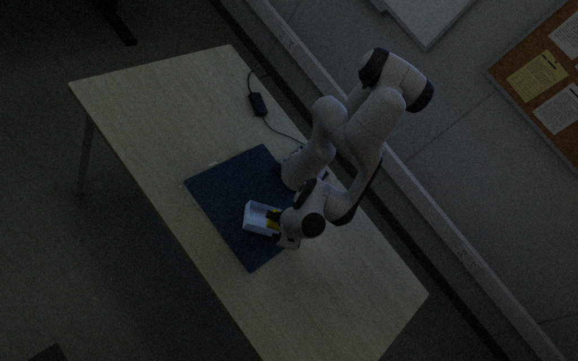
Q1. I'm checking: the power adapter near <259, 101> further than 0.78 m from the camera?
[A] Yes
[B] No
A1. A

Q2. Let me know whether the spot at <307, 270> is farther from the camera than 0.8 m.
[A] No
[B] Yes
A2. B

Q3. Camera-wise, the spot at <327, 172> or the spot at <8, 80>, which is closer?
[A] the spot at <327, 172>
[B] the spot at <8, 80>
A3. A

